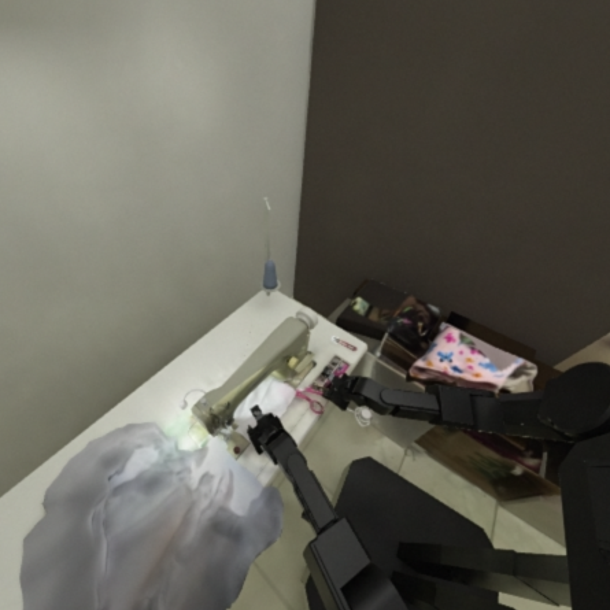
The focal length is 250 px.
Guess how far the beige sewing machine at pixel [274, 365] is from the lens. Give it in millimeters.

784 millimeters.

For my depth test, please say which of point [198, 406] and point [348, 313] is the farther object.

Point [348, 313].

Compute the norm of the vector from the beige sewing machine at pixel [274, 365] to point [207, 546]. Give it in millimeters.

465 millimeters.

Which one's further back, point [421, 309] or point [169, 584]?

Point [421, 309].

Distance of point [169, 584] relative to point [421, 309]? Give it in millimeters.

1341 millimeters.

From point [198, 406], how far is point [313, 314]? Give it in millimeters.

460 millimeters.

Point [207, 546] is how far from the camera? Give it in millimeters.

586 millimeters.

